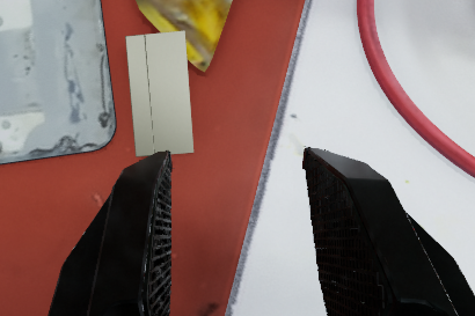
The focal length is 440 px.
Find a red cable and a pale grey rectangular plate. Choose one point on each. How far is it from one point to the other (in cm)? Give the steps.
Red cable: at (372, 49), depth ≈ 14.3 cm
Pale grey rectangular plate: at (152, 63), depth ≈ 14.2 cm
Difference across the image ≈ 7.2 cm
Depth difference = 14.3 - 14.2 = 0.1 cm
Total distance = √(difference across the image² + depth difference²) = √(7.2² + 0.1²) = 7.2 cm
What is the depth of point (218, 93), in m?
0.147
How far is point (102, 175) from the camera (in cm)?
14.8
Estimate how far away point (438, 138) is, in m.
0.141
